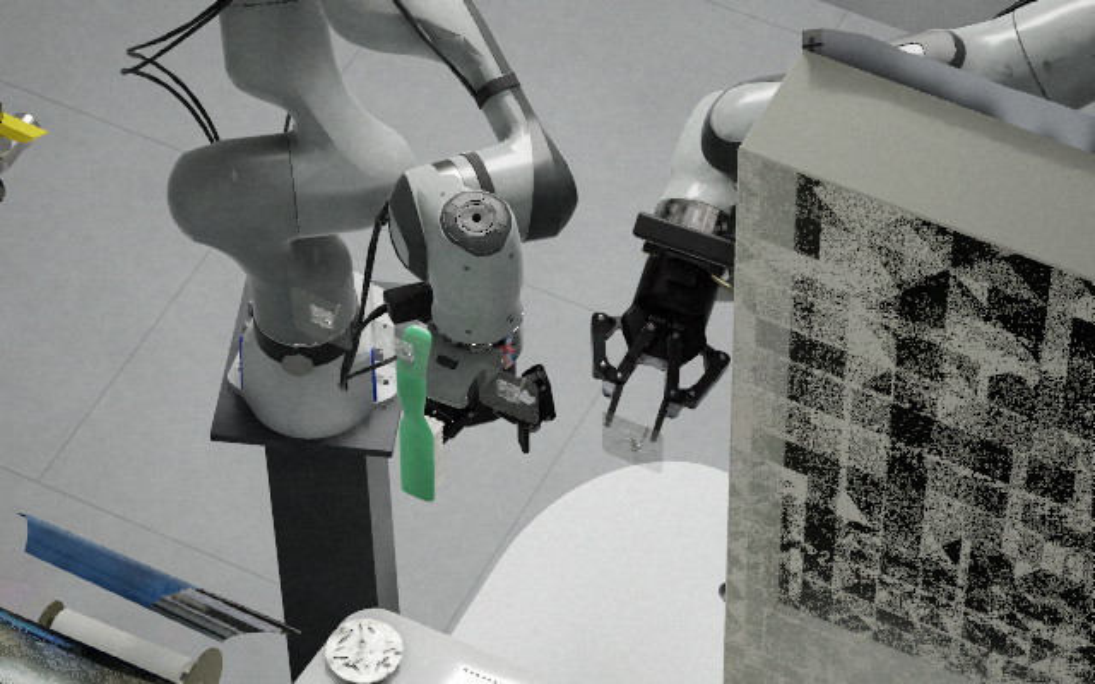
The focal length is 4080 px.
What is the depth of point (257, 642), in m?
5.258
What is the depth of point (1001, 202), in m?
3.189
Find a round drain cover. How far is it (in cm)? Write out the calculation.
Position in the image: (378, 652)
Endpoints: (325, 651), (403, 651)
Size in pixels = 403 − 325 = 78 px
Actual size ≈ 8.3 cm
Depth = focal length × actual size / size in pixels = 4080 × 8.3 / 78 = 434.2 cm
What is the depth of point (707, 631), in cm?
472.9
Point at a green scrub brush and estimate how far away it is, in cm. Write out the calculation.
Position in the image: (430, 477)
Endpoints: (398, 436), (442, 434)
Size in pixels = √((442 − 398)² + (436 − 434)²) = 44 px
Actual size ≈ 4.3 cm
Depth = focal length × actual size / size in pixels = 4080 × 4.3 / 44 = 398.7 cm
